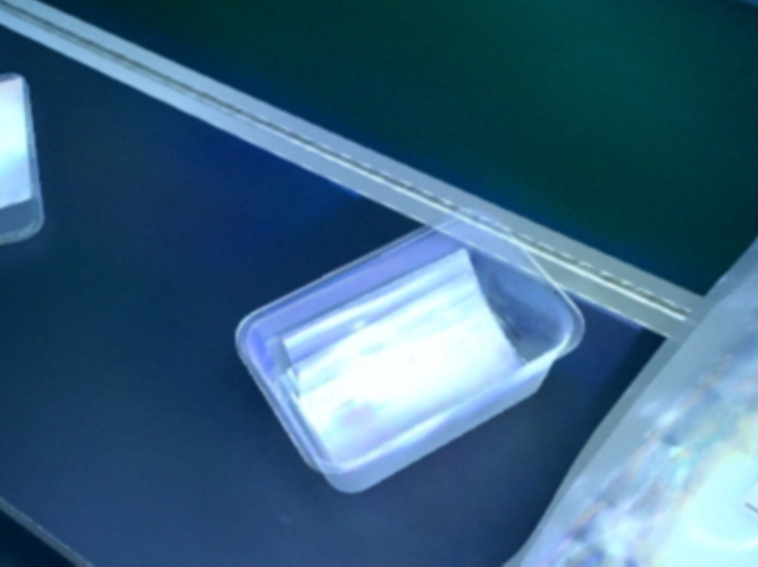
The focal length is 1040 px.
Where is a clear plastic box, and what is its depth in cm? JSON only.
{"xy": [492, 256], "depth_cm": 61.7}
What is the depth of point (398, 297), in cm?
60.7
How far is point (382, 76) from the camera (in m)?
0.80
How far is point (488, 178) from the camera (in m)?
0.73
